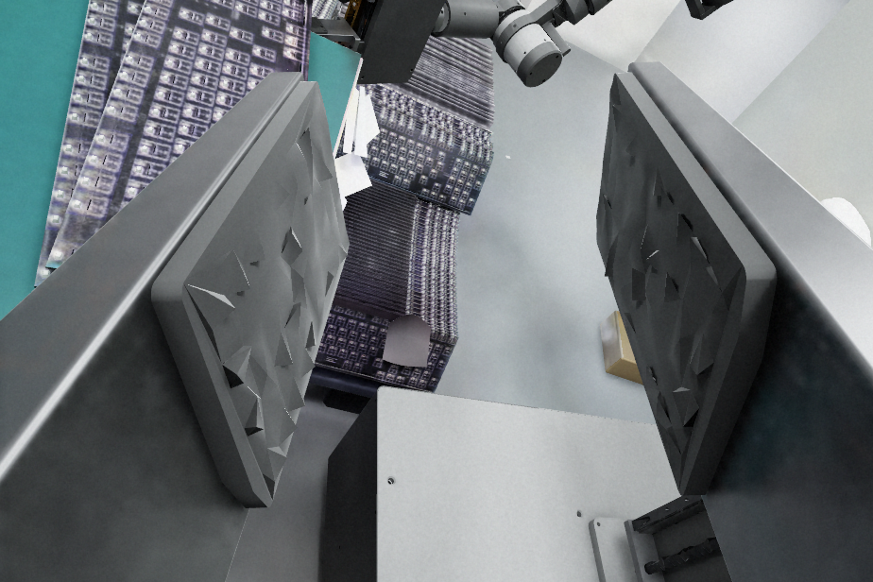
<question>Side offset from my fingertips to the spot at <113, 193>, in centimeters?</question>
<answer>21.1 centimeters left, more or less.</answer>
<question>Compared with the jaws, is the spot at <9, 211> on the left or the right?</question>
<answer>Left!</answer>
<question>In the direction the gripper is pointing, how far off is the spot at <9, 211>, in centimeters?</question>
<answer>Approximately 22.3 centimeters.</answer>
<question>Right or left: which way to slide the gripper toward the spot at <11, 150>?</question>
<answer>Left!</answer>
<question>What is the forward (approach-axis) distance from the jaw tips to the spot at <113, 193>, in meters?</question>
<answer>The spot at <113, 193>: 0.249 meters.</answer>
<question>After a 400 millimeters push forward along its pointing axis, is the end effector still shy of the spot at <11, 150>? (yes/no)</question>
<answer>no</answer>
